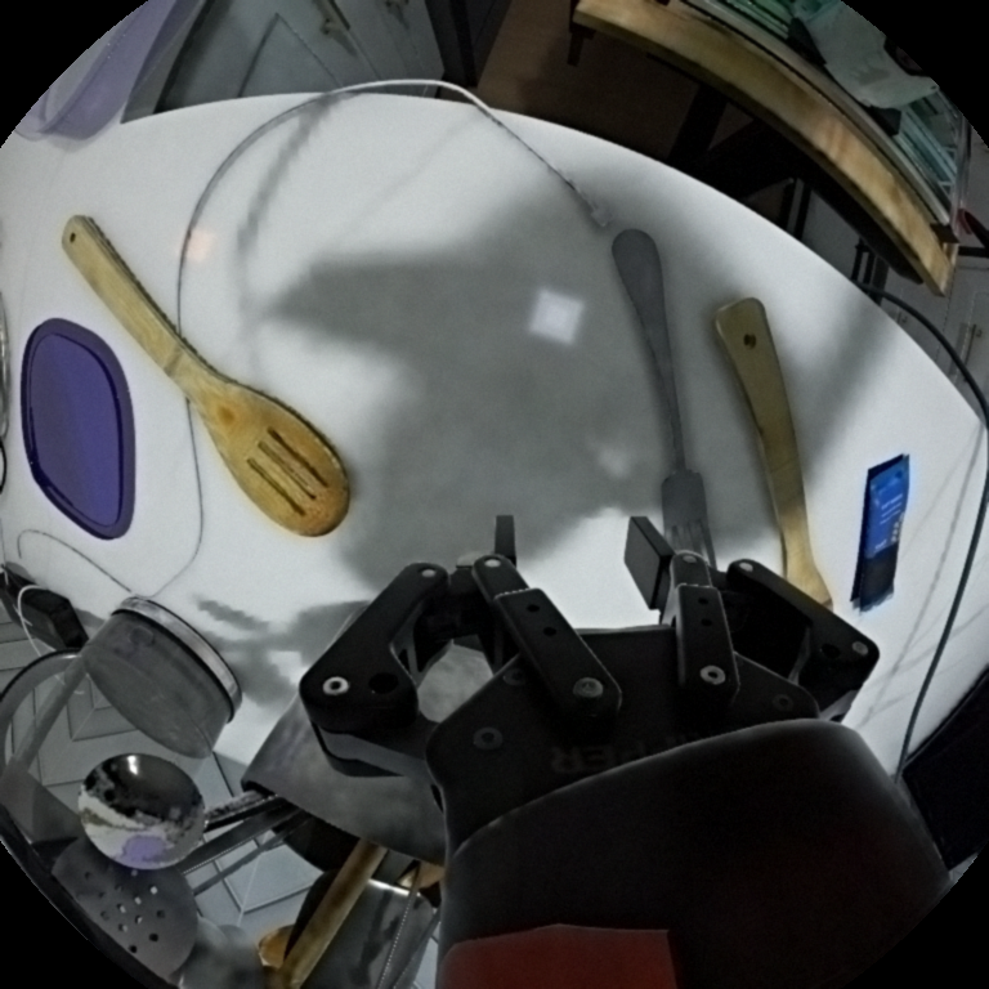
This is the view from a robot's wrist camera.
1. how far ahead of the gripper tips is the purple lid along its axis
0.049 m.
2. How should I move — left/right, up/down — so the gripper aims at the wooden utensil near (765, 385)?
Right 0.109 m; up 0.065 m.
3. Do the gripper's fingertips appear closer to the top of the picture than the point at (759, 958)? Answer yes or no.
Yes.
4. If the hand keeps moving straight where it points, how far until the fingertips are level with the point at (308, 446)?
0.043 m.
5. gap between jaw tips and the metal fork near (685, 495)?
0.087 m.
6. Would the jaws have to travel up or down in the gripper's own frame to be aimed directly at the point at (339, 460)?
Up.
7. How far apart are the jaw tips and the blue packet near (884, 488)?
0.244 m.
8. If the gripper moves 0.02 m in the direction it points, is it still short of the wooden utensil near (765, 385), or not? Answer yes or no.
Yes.
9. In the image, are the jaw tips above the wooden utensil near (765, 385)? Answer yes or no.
No.
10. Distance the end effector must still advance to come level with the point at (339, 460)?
0.044 m.
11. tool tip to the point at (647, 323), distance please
0.105 m.
